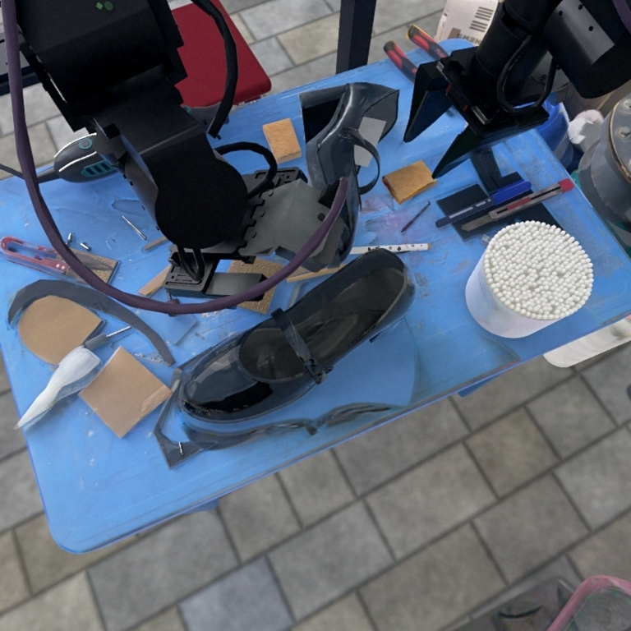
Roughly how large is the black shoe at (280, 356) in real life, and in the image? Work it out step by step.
Real size ≈ 24.0 cm
Edge pixels: (189, 414), (413, 275)
Size in pixels = √((413 − 189)² + (414 − 275)²) = 264 px
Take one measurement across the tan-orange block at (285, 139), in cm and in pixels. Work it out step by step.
Real size ≈ 3.4 cm
Edge pixels: (269, 145), (295, 136)
Size in pixels = √((295 − 269)² + (145 − 136)²) = 28 px
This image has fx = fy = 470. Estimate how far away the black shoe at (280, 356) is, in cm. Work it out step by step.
Depth = focal length × real size ÷ size in pixels = 470 × 24.0 ÷ 264 = 42.7 cm
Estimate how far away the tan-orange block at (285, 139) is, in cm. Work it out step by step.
Depth = focal length × real size ÷ size in pixels = 470 × 3.4 ÷ 28 = 57.1 cm
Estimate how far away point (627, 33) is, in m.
0.31
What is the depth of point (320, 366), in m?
0.42
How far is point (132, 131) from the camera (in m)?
0.25
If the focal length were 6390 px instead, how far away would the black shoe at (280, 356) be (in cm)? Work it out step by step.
Depth = focal length × real size ÷ size in pixels = 6390 × 24.0 ÷ 264 = 580.9 cm
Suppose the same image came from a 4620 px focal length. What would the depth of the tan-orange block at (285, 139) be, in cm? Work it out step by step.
Depth = focal length × real size ÷ size in pixels = 4620 × 3.4 ÷ 28 = 561.0 cm
